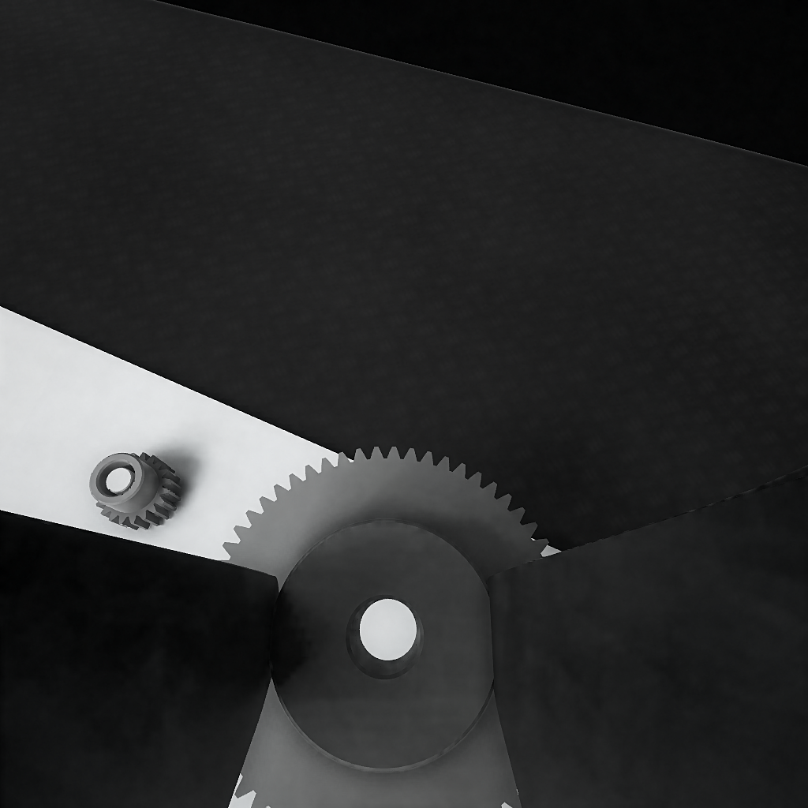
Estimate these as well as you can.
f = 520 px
Q1. How far does the arm still need to advance before the fingertips are even with the small gray gear at pixel (159,484)? Roughly is fine.
A1. 8 cm forward.

Q2. Would the tool's pointing direction hit within 5 cm of the small gray gear at pixel (159,484)? Answer yes or no.
A2. No

